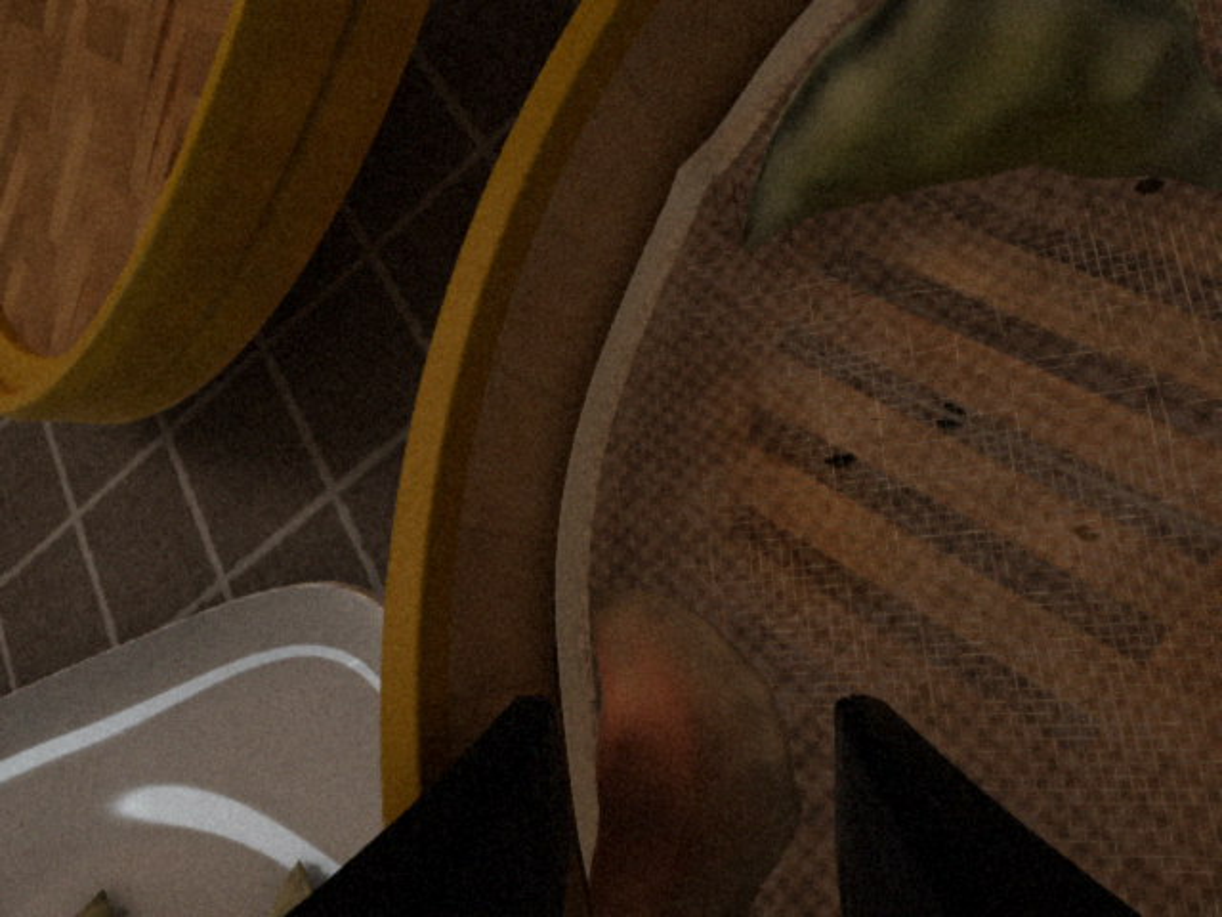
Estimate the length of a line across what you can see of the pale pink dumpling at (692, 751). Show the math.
Actual size ≈ 2.4 cm
Opposite edges: (595, 751), (792, 751)
Apparent size = 792 − 595 = 197 px
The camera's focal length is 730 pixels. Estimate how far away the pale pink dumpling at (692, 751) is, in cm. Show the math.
Depth = focal length × actual size / apparent size = 730 × 2.4 / 197 = 8.9 cm
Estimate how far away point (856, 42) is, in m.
0.09
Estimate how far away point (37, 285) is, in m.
0.19
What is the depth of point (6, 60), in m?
0.23
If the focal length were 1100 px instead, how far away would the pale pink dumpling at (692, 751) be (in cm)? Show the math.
Depth = focal length × actual size / apparent size = 1100 × 2.4 / 197 = 13.4 cm
